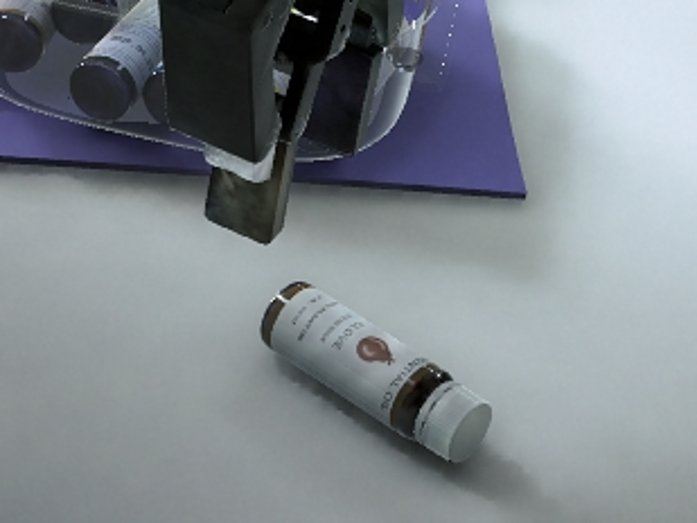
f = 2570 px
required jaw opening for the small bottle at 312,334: 23 mm.
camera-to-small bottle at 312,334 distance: 795 mm.
